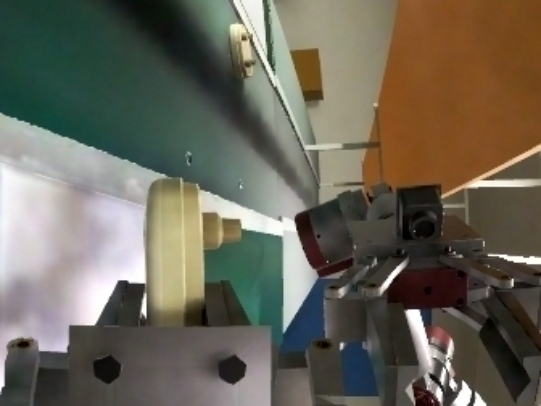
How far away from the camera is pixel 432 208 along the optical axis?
25.3cm

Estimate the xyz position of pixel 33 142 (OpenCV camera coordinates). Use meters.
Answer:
(-0.132, -0.035, 0.239)

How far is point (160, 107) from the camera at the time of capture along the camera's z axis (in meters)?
0.474

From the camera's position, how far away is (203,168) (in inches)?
24.57

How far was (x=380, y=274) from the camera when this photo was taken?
23.3 centimetres

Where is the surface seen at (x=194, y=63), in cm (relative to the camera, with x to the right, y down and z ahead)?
(-9.7, -18.6, 60.3)

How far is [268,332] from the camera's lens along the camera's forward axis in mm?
61

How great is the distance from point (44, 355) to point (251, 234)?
2.498 feet

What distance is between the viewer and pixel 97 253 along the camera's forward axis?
0.987 ft

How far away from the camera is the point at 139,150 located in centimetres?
41.7

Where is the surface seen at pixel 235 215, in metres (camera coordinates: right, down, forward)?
(-0.055, 0.019, 0.749)

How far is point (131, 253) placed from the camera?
1.164ft

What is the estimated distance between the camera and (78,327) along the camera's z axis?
0.184 feet

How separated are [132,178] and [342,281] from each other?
0.703ft
